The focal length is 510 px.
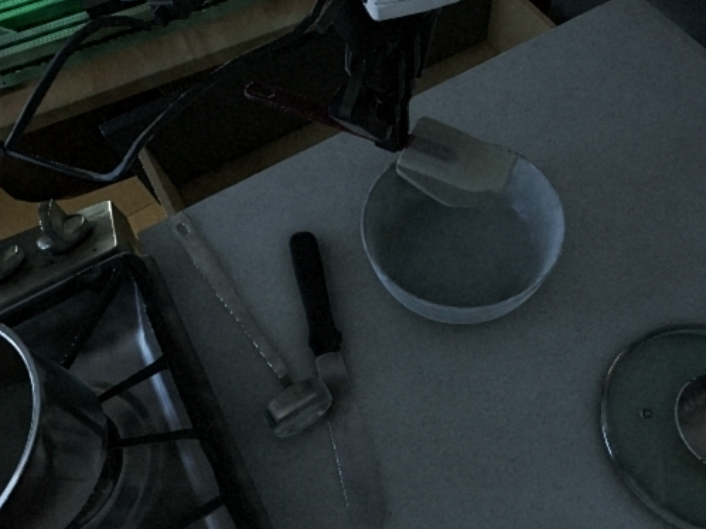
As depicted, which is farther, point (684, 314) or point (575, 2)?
point (575, 2)

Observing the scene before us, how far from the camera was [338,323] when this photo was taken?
0.48 m

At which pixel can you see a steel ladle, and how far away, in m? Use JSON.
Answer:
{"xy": [310, 399], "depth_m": 0.401}

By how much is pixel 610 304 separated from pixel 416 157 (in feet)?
0.75

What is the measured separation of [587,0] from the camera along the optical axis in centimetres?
72.6

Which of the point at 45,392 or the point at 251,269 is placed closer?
the point at 45,392

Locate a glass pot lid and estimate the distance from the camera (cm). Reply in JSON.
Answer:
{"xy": [696, 406], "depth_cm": 37.7}

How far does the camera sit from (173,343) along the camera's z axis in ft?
1.55

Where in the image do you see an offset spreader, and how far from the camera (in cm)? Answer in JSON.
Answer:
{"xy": [353, 460], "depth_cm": 42.1}

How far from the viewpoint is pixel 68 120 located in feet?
2.45

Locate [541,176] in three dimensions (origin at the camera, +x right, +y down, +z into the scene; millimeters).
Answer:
(172, -79, 457)

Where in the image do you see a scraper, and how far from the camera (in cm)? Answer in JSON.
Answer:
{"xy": [450, 154], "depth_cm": 43.2}

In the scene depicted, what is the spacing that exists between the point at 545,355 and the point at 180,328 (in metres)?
0.34

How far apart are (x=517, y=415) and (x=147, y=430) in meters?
0.35

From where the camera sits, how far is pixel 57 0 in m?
0.73

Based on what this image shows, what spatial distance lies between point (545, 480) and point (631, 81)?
1.515 feet

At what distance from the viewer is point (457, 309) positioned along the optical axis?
40.5cm

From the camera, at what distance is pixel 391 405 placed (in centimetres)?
44.1

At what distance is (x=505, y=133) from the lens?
1.864ft

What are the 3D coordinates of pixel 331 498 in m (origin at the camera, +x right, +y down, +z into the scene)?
(-0.017, 0.195, 0.411)

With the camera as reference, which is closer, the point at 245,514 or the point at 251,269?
the point at 245,514
